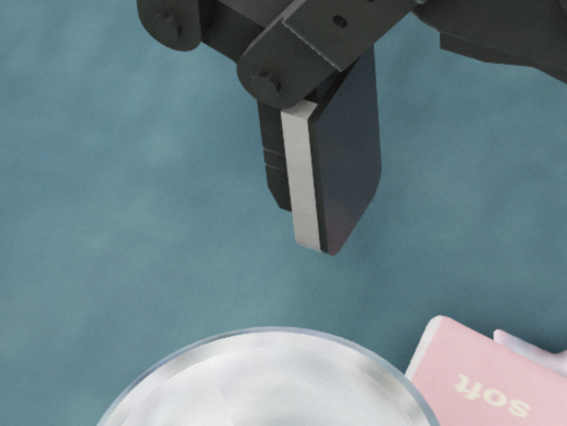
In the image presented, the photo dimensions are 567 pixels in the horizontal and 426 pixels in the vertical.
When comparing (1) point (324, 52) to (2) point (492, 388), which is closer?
(1) point (324, 52)

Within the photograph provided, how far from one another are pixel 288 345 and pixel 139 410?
2.4cm

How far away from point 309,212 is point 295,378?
0.05 meters

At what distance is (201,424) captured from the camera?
339 millimetres

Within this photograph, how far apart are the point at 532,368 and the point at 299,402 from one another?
0.09m

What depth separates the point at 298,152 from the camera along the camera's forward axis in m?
0.37

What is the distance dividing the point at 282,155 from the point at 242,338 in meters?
0.06

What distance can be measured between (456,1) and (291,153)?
57mm

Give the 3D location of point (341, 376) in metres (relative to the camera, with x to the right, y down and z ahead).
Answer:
(0.009, 0.025, 0.327)

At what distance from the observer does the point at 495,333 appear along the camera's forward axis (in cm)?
44.6

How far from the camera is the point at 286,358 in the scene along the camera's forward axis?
1.075 ft

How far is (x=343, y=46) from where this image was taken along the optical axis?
331 millimetres

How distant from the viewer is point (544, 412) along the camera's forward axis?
0.41 meters

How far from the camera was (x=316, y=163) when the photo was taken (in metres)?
0.37

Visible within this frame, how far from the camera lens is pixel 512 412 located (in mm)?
416

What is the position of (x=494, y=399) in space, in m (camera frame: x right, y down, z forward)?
(0.041, 0.036, 0.418)

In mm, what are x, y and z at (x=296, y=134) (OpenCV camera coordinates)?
(2, -13, 363)

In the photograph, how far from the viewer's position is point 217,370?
0.33m

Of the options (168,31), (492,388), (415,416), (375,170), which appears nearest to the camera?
(415,416)

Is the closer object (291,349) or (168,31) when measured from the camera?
(291,349)

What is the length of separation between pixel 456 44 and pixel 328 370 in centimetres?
5.4

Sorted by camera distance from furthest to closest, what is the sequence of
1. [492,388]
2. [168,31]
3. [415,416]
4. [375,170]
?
[492,388] > [375,170] > [168,31] > [415,416]
